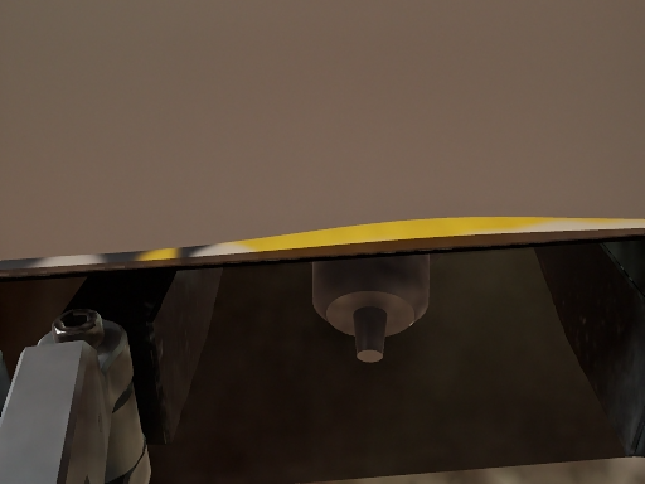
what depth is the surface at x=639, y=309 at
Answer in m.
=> About 0.081 meters.
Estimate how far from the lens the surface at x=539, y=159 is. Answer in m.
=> Its depth is about 0.075 meters.
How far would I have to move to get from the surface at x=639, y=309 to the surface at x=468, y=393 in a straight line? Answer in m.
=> Around 0.078 meters, point to point.
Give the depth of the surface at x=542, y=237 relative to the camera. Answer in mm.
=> The surface at x=542, y=237 sits about 73 millimeters away.
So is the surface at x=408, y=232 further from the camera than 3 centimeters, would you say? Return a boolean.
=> true
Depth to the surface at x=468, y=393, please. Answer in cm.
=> Roughly 15.4 centimeters.
